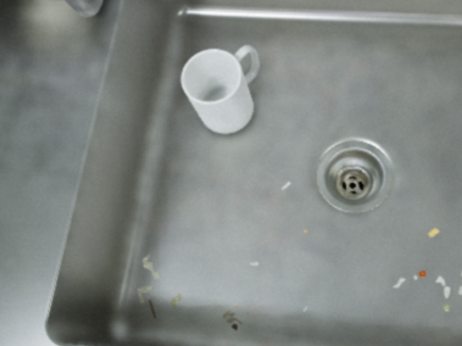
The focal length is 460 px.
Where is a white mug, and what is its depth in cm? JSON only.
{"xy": [202, 73], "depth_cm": 67.9}
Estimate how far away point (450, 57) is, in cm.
72.1
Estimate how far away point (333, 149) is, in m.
0.70
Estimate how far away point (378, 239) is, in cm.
65.5
